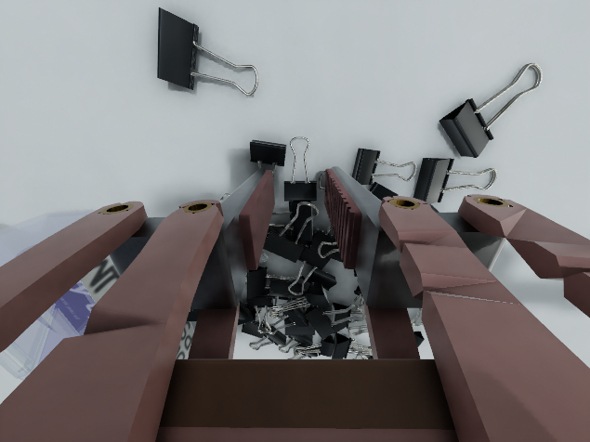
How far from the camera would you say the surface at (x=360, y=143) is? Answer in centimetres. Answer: 11.3
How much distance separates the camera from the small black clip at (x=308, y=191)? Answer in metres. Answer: 0.119
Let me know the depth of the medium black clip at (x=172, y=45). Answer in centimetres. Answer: 8.8
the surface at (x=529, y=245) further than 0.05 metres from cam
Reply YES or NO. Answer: NO
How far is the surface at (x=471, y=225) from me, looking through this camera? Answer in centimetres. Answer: 4.5
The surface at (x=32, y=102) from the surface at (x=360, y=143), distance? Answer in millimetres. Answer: 176
